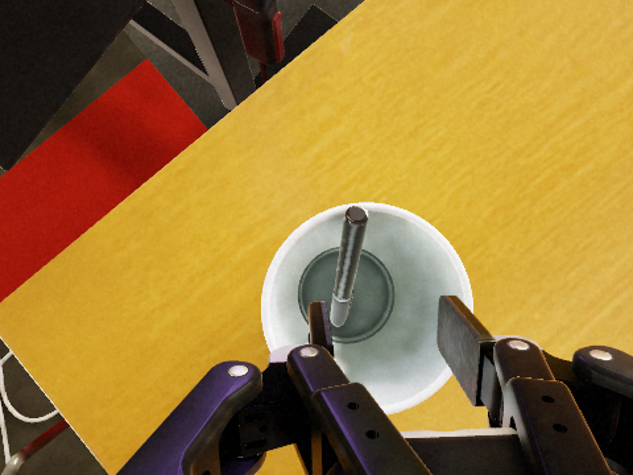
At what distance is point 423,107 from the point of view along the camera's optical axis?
1.124ft

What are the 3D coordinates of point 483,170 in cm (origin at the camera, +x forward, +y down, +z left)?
(34.0, -4.9, -12.4)

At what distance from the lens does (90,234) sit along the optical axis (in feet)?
1.08

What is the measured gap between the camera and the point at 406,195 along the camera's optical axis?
338mm

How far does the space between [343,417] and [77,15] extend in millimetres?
315

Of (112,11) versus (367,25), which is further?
(367,25)

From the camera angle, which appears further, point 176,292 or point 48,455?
point 48,455

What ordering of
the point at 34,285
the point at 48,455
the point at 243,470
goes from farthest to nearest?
the point at 48,455 → the point at 34,285 → the point at 243,470

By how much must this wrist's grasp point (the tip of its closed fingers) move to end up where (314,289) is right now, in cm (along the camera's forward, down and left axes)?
(15.5, 0.6, 2.6)

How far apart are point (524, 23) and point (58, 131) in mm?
1061

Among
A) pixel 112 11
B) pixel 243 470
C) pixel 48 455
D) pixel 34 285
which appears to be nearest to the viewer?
pixel 243 470

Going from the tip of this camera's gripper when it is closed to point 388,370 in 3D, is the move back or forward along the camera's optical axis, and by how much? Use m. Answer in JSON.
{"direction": "forward", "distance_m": 0.077}

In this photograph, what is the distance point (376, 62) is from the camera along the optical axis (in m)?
0.34

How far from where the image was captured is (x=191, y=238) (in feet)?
1.09

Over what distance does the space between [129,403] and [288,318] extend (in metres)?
0.15

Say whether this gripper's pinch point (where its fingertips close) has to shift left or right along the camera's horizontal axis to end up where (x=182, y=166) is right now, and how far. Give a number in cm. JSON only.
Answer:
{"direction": "left", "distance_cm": 12.4}

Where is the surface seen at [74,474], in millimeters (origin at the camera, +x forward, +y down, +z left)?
(1015, 540, 552)

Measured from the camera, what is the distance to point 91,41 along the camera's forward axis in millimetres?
289

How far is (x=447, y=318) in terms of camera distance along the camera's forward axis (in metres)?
0.16

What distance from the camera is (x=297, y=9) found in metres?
1.10

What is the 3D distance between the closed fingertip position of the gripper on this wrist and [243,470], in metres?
0.08

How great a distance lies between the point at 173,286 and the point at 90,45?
0.17 m

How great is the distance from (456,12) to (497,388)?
1.029 ft

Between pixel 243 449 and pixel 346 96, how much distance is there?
281mm

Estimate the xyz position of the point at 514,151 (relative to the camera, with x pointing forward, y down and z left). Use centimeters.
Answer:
(34.2, -6.4, -14.8)

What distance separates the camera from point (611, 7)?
0.35 m

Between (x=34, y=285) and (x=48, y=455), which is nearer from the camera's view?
(x=34, y=285)
